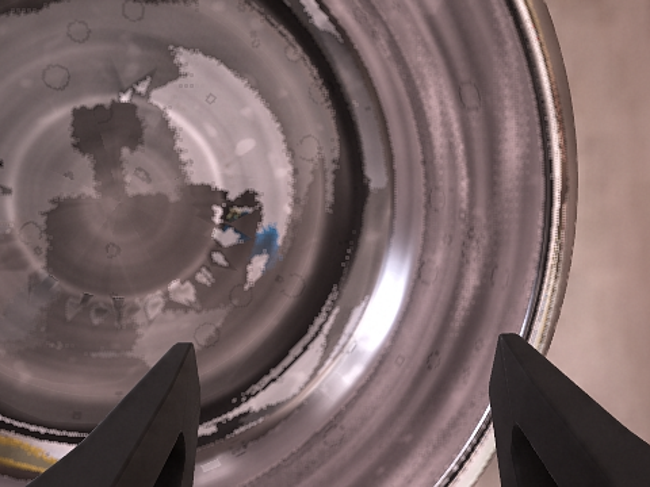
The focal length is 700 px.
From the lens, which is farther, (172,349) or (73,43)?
(73,43)

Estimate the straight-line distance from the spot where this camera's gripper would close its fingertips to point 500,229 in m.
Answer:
0.074

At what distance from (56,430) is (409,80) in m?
0.137

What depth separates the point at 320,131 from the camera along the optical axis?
20.3 cm

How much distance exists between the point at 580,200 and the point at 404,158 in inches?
3.25

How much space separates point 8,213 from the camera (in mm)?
183

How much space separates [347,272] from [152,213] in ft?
0.195

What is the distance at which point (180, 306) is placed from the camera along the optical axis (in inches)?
7.97

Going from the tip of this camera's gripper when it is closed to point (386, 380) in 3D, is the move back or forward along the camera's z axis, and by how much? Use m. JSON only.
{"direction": "forward", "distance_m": 0.077}

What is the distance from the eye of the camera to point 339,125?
203 mm

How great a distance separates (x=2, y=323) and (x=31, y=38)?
0.247ft

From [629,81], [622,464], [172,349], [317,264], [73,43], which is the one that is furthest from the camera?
[629,81]

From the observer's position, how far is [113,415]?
0.305 feet

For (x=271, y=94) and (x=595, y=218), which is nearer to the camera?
(x=271, y=94)

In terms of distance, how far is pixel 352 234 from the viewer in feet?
0.688

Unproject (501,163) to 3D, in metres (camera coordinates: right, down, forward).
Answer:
(0.044, -0.020, 0.174)

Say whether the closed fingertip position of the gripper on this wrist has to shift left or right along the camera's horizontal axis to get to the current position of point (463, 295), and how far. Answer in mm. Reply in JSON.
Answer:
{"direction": "right", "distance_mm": 34}

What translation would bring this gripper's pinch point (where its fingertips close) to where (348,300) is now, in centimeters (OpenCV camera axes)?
(0.4, -0.4, 8.9)

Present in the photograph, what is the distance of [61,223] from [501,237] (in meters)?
0.115

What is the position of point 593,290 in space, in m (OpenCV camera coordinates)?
(0.098, 0.017, 0.256)

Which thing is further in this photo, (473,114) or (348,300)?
(348,300)

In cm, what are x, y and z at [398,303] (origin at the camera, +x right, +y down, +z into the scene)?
(2.1, 1.7, 20.4)

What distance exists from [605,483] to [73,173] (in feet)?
0.503

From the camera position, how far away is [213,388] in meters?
0.208

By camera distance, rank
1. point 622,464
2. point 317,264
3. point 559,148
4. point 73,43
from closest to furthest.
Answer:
point 622,464 < point 559,148 < point 73,43 < point 317,264

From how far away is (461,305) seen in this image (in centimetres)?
18.8

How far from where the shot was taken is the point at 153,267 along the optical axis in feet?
0.647
